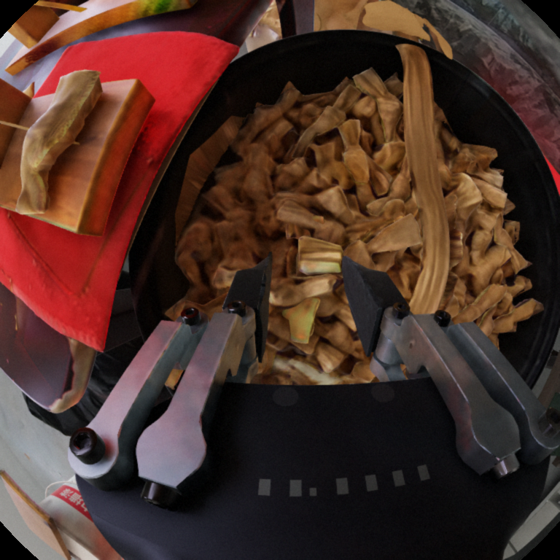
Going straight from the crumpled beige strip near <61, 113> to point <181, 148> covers 9cm.
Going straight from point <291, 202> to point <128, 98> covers 11cm.
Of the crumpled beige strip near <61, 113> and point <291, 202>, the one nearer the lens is the crumpled beige strip near <61, 113>.
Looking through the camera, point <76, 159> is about 6cm away.
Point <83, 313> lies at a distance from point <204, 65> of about 12cm.
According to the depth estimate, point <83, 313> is 8cm from the camera.
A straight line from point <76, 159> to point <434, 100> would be 25cm long.
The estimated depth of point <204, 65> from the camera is 8cm.
